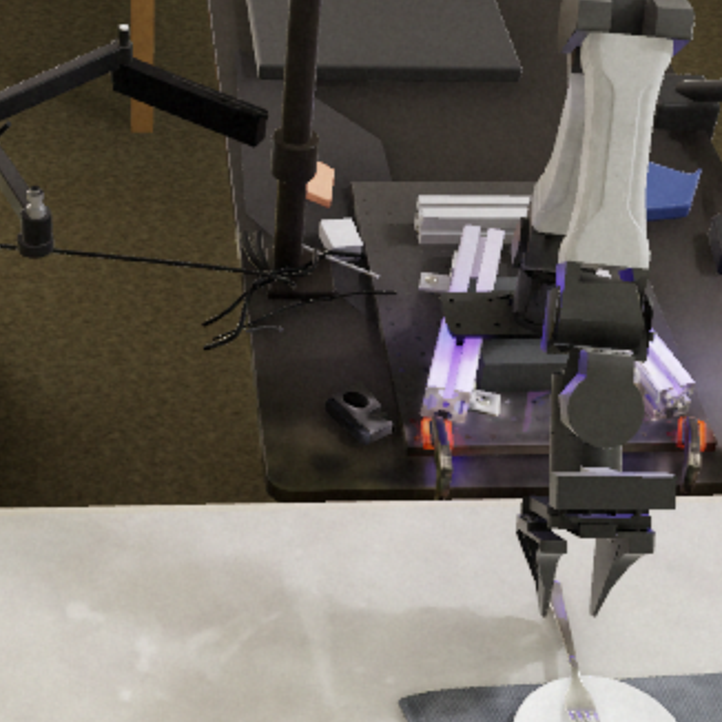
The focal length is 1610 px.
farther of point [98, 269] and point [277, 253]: point [98, 269]
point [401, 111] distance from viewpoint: 2.03 m
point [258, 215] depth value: 1.83 m
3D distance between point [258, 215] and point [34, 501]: 0.84 m
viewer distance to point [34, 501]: 2.46 m
